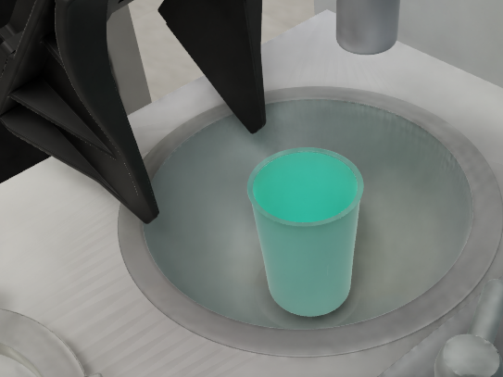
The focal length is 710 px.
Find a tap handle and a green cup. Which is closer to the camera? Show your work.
Tap handle: pixel (485, 361), depth ≈ 16.8 cm
Green cup: pixel (318, 215), depth ≈ 33.7 cm
Compare the depths: 16.8 < 33.7
Closer: tap handle
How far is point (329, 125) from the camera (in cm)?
36.1
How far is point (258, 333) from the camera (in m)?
0.255
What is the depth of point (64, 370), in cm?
24.6
